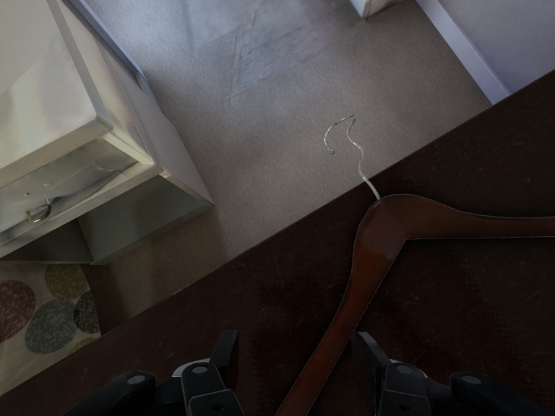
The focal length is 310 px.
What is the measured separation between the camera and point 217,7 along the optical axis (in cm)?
127.1

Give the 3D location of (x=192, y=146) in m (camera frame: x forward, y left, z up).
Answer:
(1.173, 0.318, 0.231)

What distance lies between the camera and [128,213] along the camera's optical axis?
1.051m

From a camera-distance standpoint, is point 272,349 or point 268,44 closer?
point 272,349

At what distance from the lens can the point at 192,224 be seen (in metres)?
1.121

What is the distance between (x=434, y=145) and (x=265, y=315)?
0.752 feet

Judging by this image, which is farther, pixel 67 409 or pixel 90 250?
pixel 90 250

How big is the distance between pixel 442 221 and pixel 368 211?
65mm

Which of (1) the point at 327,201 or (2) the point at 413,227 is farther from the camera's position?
(1) the point at 327,201

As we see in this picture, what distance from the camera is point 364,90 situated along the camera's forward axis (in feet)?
3.811

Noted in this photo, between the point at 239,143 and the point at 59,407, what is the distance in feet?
3.195

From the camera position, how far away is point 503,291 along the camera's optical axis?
278mm

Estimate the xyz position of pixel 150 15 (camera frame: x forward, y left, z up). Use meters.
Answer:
(1.288, 0.521, 0.791)

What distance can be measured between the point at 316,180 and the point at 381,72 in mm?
479

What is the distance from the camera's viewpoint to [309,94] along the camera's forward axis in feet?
3.854

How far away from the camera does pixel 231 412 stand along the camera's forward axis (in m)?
0.075

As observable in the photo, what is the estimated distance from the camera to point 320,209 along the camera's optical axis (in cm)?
30.1

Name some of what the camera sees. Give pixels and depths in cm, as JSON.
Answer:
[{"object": "wooden coat hanger", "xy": [384, 237], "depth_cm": 28.1}]
